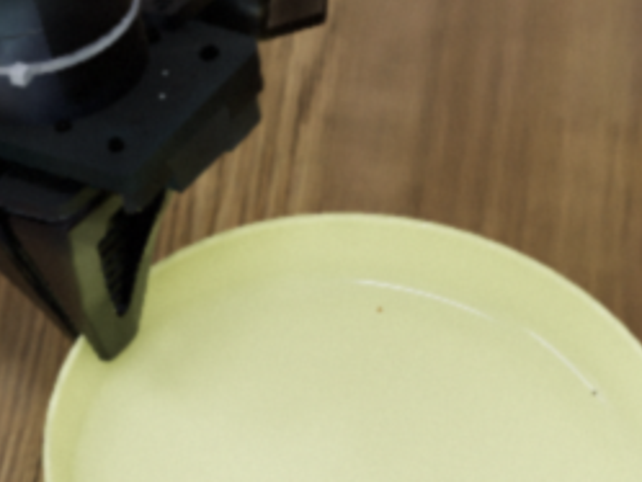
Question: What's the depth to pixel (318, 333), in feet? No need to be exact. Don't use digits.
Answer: five feet

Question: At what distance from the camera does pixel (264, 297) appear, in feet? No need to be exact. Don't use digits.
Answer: five feet

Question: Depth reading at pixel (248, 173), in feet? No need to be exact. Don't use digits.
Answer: six feet

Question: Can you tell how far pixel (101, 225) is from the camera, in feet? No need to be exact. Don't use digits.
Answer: five feet

